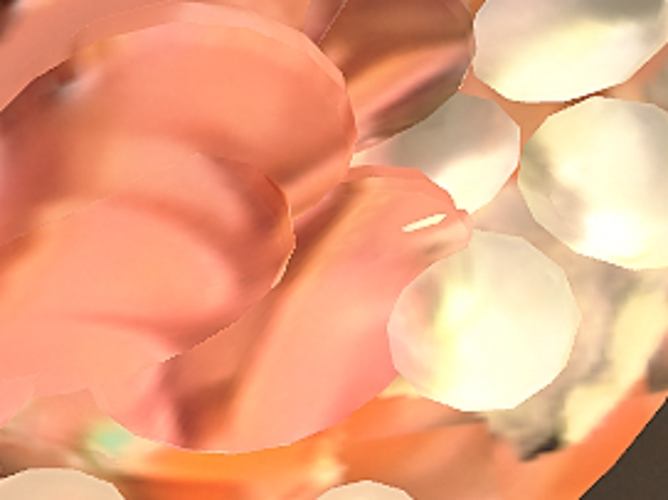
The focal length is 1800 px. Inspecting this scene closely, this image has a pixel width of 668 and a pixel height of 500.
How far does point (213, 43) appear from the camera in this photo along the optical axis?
0.143 metres

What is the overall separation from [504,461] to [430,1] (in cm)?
7.4

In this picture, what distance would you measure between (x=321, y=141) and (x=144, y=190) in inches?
0.63

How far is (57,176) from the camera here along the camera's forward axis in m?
0.152

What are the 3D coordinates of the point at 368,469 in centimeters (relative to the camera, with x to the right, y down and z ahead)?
(0.4, 2.6, 21.3)

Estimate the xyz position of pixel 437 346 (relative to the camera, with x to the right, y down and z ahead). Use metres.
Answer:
(0.011, 0.010, 0.192)

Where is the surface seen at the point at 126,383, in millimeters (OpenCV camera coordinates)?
(-21, 14, 189)

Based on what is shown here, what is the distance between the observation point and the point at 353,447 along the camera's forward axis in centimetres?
21.1

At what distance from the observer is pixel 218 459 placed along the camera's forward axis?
0.209 metres

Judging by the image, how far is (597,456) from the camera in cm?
21.2

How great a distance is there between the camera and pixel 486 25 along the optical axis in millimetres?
176

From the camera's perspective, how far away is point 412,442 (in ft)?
0.690

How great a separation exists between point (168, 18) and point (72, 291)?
0.037 meters

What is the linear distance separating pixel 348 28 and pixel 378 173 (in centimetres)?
2.3

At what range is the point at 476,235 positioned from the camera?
0.626 feet

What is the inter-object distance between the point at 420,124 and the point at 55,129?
4.6cm

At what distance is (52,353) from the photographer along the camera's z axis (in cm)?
17.8

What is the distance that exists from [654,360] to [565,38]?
0.153 ft
